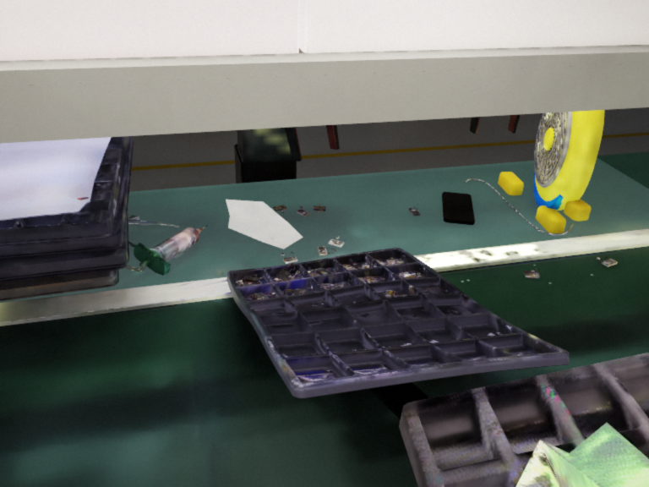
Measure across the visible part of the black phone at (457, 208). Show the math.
Real size ~ 7.6 cm
Edge pixels: (442, 208), (473, 208)
Apparent size = 473 - 442 = 31 px
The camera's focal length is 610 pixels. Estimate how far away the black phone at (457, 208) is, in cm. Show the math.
Distance = focal length * real size / apparent size = 610 * 7.6 / 31 = 149.5 cm
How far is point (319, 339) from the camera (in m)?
0.836
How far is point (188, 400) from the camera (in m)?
0.926
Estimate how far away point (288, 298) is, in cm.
100.9
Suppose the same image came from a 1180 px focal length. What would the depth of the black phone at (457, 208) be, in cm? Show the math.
Distance = focal length * real size / apparent size = 1180 * 7.6 / 31 = 289.3 cm
